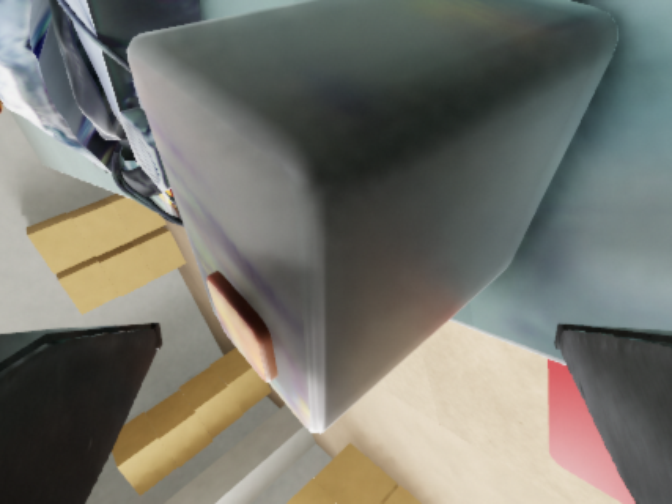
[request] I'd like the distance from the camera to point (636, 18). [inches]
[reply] The camera is 3.4 inches from point (636, 18).
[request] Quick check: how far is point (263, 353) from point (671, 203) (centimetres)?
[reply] About 10.8 centimetres.
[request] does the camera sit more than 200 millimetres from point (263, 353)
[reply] Nope
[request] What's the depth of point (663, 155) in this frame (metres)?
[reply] That's 0.095 metres.
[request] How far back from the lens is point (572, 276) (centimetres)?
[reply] Looks like 12.9 centimetres.
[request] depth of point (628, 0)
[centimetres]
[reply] 8.7 centimetres from the camera.
